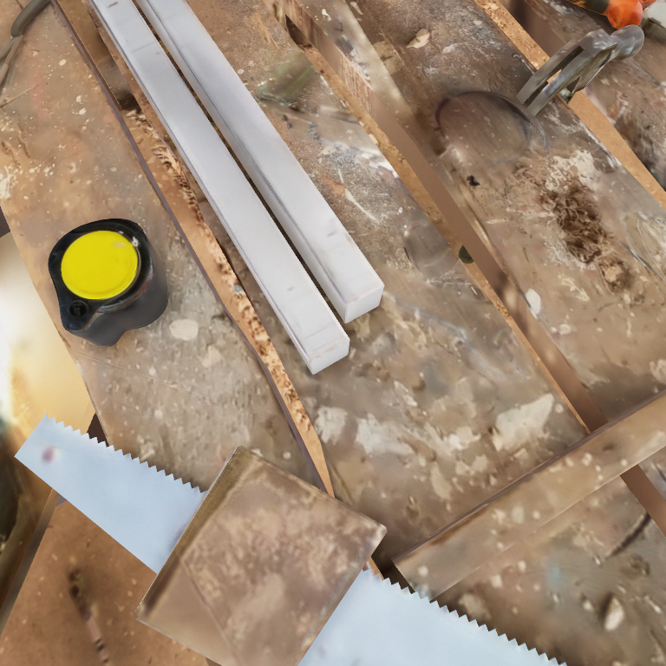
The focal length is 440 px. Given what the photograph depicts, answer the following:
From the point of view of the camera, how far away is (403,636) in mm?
257

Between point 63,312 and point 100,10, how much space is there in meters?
0.277

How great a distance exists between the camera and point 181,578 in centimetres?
24.2

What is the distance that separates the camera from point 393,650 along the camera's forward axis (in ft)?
0.837

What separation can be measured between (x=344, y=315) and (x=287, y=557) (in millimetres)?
160

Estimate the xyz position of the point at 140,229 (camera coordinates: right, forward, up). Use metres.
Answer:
(-0.138, 0.313, 0.074)

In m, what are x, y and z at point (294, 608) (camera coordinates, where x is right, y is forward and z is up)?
(-0.021, 0.239, -0.151)

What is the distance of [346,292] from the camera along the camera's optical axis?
0.297m

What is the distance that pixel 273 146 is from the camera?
331mm

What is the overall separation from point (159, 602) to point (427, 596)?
0.506 ft

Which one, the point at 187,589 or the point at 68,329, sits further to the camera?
the point at 68,329

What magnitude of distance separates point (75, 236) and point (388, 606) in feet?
1.055

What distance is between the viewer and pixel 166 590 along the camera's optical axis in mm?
240

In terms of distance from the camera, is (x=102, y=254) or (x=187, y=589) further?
(x=102, y=254)

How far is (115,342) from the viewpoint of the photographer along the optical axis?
328 millimetres

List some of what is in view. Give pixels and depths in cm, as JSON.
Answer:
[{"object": "tape measure", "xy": [90, 271], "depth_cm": 30.0}, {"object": "hand saw", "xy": [143, 509], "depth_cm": 27.2}, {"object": "dark power cord", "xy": [18, 27], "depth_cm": 41.1}, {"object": "silver-grey bars", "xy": [284, 270], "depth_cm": 30.2}, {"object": "wooden block", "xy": [303, 563], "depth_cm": 24.5}]

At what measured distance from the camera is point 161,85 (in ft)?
1.144

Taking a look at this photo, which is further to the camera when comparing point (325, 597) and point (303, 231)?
point (303, 231)
